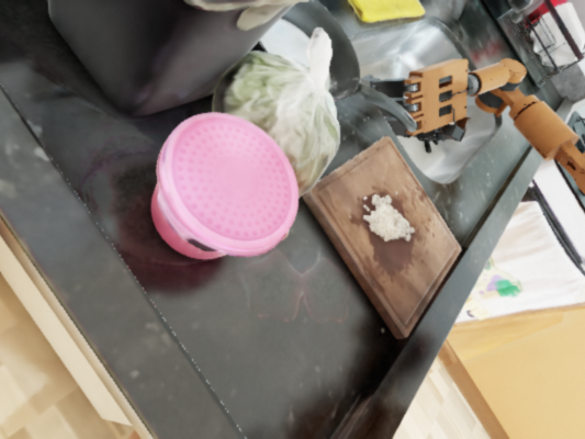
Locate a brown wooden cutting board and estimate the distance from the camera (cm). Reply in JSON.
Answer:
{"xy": [335, 199], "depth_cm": 51.5}

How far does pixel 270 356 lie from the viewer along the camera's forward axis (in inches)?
15.74

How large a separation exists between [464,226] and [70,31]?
2.226 ft

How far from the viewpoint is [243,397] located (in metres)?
0.368

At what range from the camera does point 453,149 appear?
3.563 feet

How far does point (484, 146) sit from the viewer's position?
0.915 metres

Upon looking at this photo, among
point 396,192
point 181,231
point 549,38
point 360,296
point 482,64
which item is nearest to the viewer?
point 181,231

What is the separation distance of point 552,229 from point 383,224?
0.923m

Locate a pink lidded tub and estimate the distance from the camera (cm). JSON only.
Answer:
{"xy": [194, 243], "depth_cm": 30.4}

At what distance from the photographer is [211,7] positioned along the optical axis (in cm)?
25.7

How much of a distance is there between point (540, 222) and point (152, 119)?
120.2cm

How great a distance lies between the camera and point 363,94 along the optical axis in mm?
604

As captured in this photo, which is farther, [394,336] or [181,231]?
[394,336]

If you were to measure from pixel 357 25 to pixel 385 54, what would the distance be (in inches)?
11.89

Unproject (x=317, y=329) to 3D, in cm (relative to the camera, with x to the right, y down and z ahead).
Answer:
(3.0, 13.0, 44.5)

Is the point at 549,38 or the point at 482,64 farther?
the point at 549,38

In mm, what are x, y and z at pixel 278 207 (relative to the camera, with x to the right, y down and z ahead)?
(-13, -11, 357)

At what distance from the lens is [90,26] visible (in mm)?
340

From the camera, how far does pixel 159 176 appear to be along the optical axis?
0.307 m
